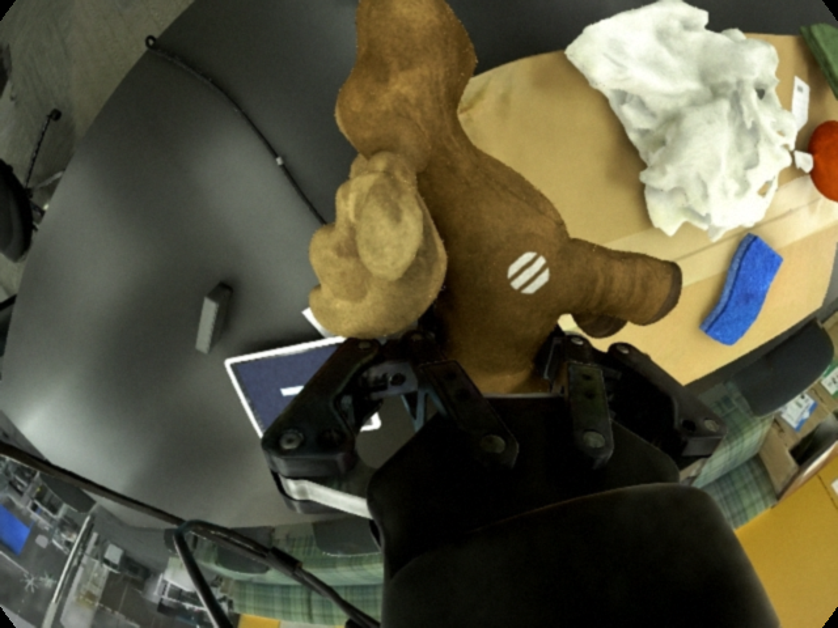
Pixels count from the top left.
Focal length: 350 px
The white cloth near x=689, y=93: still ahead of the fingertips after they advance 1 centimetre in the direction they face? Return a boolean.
true
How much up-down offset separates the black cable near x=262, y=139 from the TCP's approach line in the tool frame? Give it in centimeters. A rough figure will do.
Approximately 11 centimetres up.
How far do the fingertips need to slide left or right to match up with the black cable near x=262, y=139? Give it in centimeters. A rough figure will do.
From here, 25 centimetres left.
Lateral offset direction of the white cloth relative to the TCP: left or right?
My answer: right.
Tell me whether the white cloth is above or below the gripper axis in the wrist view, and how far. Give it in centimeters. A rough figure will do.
Move 14 centimetres up.
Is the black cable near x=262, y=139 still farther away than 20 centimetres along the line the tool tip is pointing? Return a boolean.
true
